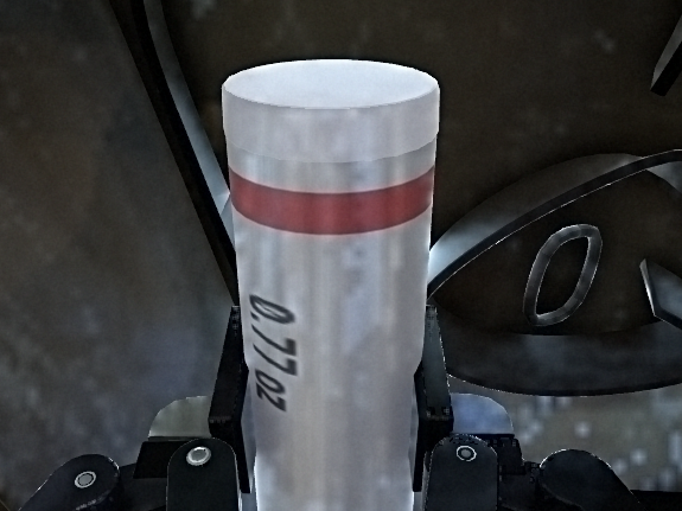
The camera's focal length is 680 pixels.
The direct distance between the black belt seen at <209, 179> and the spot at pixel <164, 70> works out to 3.9 cm.
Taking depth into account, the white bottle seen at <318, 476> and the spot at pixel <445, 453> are 3.1 cm apart.
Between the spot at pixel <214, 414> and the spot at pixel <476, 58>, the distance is 14.4 cm.
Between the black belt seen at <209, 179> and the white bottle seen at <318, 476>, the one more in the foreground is the white bottle.
